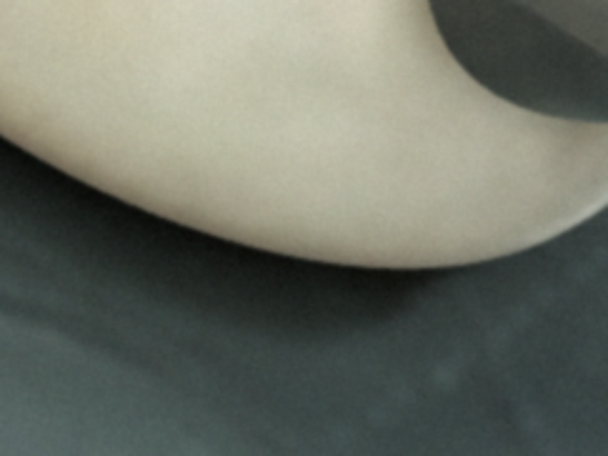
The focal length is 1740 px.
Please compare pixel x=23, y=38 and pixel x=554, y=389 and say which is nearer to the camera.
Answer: pixel x=23, y=38
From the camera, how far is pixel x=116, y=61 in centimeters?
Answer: 14.2 centimeters
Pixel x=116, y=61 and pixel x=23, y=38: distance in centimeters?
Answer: 0.8 centimeters
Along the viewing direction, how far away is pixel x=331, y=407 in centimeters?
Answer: 15.2 centimeters
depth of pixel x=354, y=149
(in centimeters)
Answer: 14.6 centimeters
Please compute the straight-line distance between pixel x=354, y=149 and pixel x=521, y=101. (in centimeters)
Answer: 1.5 centimeters
